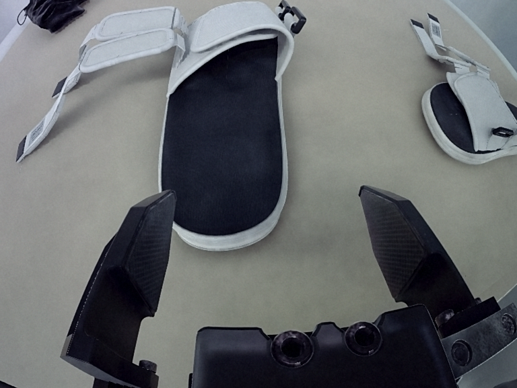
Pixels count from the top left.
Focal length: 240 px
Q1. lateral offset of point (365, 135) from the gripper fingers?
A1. Right by 88 millimetres.

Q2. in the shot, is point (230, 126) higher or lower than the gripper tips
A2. Higher.

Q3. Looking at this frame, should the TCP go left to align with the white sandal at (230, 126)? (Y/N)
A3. Y.

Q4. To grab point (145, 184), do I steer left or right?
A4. Left.

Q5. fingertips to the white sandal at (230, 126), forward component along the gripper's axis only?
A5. 67 millimetres.

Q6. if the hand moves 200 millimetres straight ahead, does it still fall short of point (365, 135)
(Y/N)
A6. N.

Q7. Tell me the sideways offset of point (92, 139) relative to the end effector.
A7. Left by 150 millimetres.

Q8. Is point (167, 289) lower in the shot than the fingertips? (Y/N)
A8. Y.

